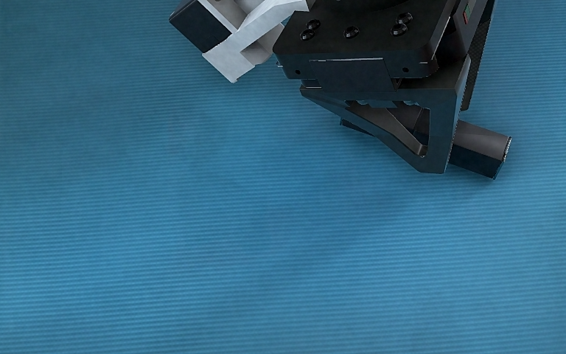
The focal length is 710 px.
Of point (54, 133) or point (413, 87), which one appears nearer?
point (413, 87)

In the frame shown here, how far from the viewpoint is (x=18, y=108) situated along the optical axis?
0.36 metres

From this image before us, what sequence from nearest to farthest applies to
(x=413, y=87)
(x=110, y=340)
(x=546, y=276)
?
(x=413, y=87) → (x=110, y=340) → (x=546, y=276)

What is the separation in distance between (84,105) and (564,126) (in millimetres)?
250

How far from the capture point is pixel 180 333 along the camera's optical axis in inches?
11.89

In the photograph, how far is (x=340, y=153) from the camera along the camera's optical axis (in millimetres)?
355

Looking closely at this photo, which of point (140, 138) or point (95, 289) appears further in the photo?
point (140, 138)

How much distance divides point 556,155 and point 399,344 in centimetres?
13.4

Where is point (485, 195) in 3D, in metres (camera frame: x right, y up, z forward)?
(0.099, -0.009, 0.345)

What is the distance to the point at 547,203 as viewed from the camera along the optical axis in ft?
1.13

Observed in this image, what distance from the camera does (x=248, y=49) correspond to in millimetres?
338

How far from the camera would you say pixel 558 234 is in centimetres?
33.4

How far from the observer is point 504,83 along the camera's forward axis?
38.4cm

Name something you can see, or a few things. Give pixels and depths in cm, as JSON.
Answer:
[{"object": "long black bar", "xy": [482, 155], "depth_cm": 33.8}]

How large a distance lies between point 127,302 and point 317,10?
0.15m

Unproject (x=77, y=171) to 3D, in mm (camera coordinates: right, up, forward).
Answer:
(-100, 3, 344)

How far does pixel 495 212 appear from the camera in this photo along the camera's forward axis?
340 mm

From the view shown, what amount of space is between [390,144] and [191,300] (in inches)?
4.50
